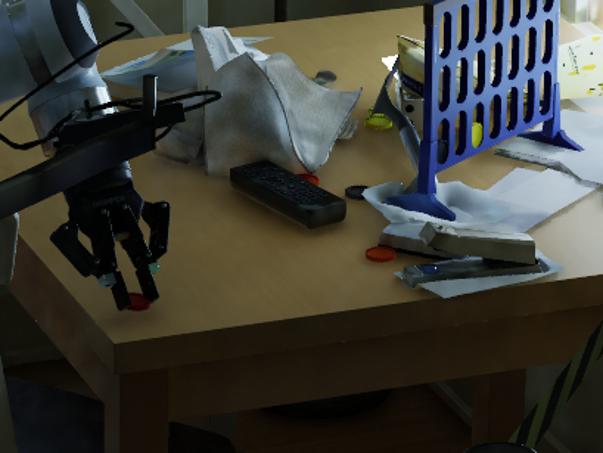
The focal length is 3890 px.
The scene depth at point (44,118) is 408 centimeters.
Along the camera's viewing axis, the patterned paper cup @ (600,75) is 469 centimeters out.
Looking at point (370,449) and point (332,132), the one further back is point (370,449).
